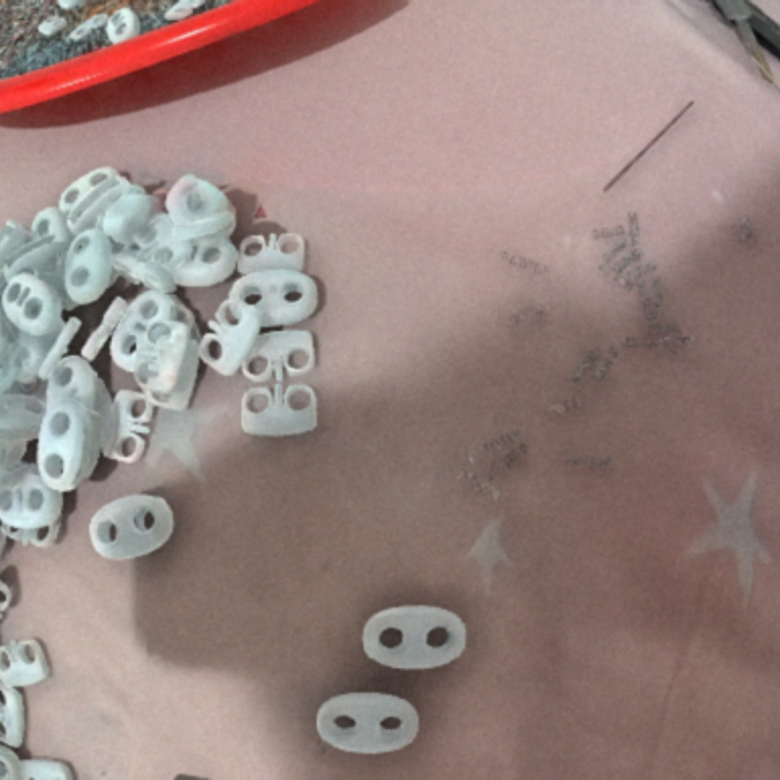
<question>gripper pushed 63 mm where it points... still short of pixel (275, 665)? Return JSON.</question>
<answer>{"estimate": false}</answer>
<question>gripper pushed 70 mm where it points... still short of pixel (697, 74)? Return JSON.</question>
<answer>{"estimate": false}</answer>
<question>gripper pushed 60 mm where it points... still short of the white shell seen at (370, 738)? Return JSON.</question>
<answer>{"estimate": false}</answer>
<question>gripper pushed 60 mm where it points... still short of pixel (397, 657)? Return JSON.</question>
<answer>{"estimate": false}</answer>
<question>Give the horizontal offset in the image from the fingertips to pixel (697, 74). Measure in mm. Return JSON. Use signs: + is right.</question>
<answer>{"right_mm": 143}</answer>
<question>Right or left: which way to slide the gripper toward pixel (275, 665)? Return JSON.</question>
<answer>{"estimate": "left"}</answer>
